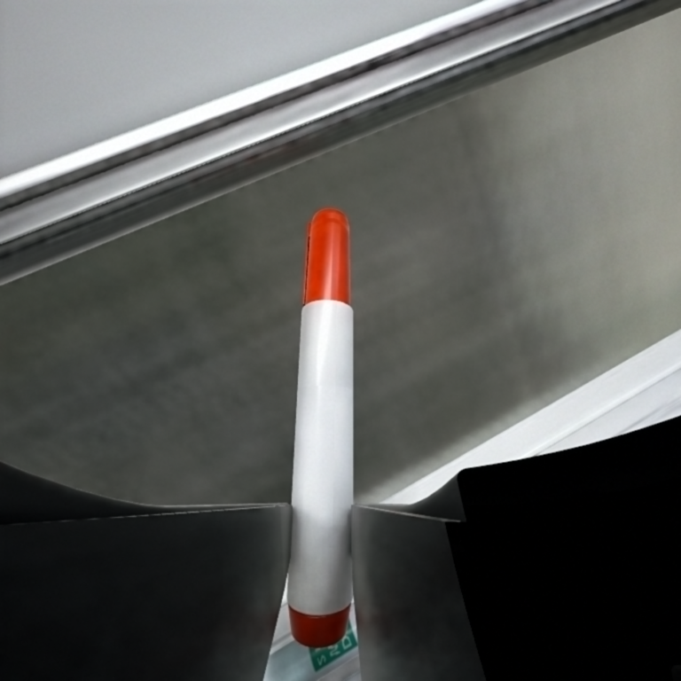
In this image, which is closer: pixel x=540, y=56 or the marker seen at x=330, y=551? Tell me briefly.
The marker seen at x=330, y=551 is nearer.

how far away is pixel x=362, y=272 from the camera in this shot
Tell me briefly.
I'd estimate 42.8 centimeters.

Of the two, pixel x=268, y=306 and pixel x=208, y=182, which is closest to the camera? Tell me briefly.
pixel x=208, y=182

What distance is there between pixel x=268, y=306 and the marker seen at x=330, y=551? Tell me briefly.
Around 36.8 centimeters, point to point.

